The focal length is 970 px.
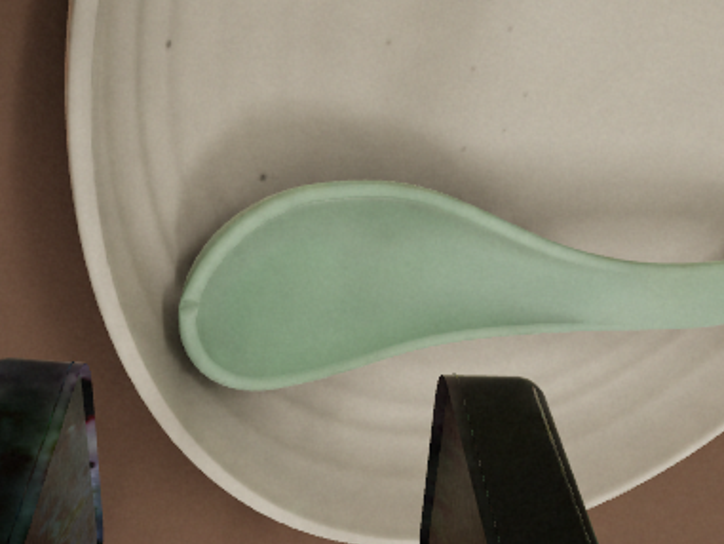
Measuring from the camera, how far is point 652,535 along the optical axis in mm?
304

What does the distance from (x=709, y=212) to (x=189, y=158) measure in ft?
0.418

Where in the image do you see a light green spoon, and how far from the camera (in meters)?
(320, 290), 0.168 meters

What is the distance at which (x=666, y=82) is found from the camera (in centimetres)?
19.2

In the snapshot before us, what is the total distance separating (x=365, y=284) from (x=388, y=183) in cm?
2.6

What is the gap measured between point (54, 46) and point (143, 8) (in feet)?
0.054

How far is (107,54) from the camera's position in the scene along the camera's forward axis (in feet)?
0.398

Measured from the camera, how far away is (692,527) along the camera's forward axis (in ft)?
1.034

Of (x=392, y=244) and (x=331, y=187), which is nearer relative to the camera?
(x=331, y=187)

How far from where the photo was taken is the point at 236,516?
202mm

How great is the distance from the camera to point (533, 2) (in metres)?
0.165

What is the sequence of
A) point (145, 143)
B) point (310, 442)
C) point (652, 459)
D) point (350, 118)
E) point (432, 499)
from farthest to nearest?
point (652, 459)
point (310, 442)
point (350, 118)
point (145, 143)
point (432, 499)

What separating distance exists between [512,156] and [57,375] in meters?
0.127

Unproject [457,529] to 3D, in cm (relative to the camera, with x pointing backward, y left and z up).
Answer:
(-7.1, -0.7, -1.9)

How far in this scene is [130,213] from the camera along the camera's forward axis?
0.136 meters

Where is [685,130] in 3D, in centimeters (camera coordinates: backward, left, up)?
(-20.2, -6.4, 2.8)

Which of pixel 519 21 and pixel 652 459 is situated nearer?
pixel 519 21

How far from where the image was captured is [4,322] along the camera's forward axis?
0.151 meters
